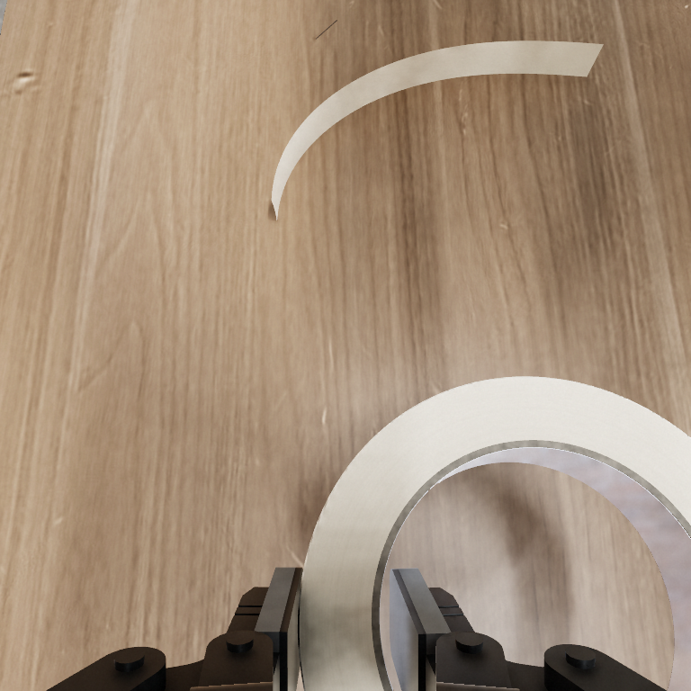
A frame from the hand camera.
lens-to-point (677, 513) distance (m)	0.145
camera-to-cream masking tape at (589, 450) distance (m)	0.150
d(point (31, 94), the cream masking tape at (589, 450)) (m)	0.335
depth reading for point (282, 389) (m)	0.272
